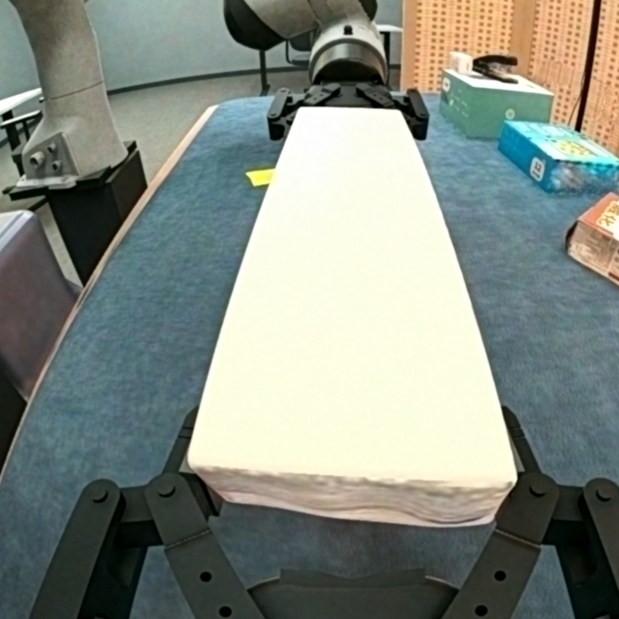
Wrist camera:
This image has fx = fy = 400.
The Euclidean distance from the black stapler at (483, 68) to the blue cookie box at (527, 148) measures 30 centimeters.
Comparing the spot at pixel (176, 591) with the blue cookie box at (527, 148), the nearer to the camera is the spot at pixel (176, 591).
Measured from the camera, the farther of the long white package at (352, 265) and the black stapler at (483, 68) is the black stapler.
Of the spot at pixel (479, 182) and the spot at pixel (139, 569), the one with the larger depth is the spot at pixel (479, 182).
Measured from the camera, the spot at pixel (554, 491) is 8 centimeters away.
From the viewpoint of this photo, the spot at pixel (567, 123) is 78 centimeters away.
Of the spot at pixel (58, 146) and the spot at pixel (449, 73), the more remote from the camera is the spot at pixel (449, 73).
